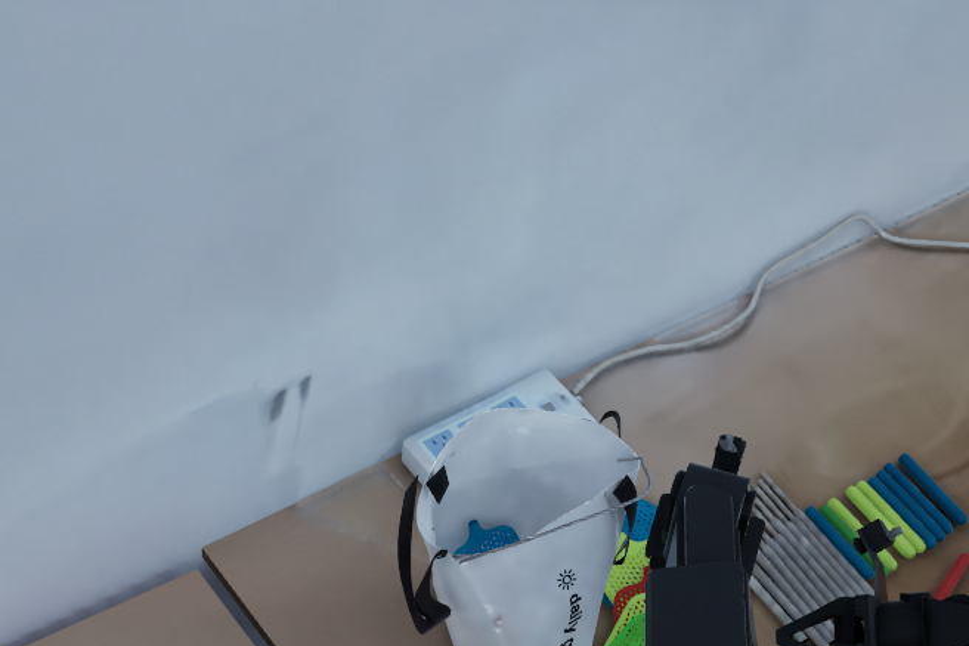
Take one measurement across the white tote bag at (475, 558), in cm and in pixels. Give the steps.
True span ≈ 19.7 cm
Endpoints: (397, 536), (603, 594)
Apparent span = sqrt((603 - 397)^2 + (594 - 536)^2) = 214 px
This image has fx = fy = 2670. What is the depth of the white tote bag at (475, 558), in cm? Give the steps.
Distance from the camera = focal length * true span / apparent span = 2670 * 19.7 / 214 = 245.8 cm
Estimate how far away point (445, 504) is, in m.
2.552
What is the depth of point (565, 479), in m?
2.538
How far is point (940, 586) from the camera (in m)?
2.687
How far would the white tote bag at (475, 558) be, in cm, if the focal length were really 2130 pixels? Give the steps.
Distance from the camera = focal length * true span / apparent span = 2130 * 19.7 / 214 = 196.1 cm
